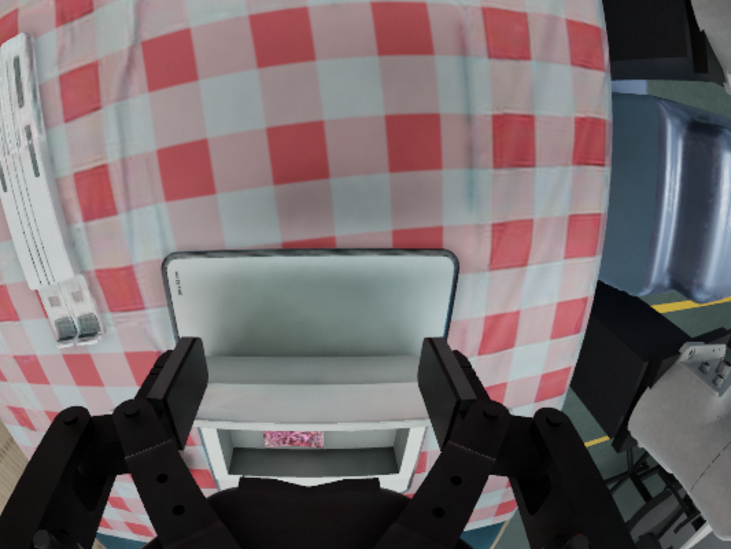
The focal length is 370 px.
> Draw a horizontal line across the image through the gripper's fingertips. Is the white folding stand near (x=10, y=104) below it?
No.
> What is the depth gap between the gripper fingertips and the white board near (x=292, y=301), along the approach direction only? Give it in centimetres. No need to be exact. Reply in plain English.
The approach-axis offset between the TCP and the white board near (x=292, y=301) is 14 cm.
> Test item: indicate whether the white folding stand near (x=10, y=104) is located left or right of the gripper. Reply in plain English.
For alignment with the white folding stand near (x=10, y=104), the direction of travel is left.
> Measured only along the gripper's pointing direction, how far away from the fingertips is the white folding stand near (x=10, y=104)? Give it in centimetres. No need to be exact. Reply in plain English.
Only counting the approach direction, the white folding stand near (x=10, y=104) is forward of the fingertip plane by 12 cm.
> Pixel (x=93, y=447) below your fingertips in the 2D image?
Yes.
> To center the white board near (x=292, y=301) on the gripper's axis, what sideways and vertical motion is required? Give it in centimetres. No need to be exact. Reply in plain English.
To line the gripper up with the white board near (x=292, y=301) in its own frame, it should move 2 cm to the left and 5 cm down.
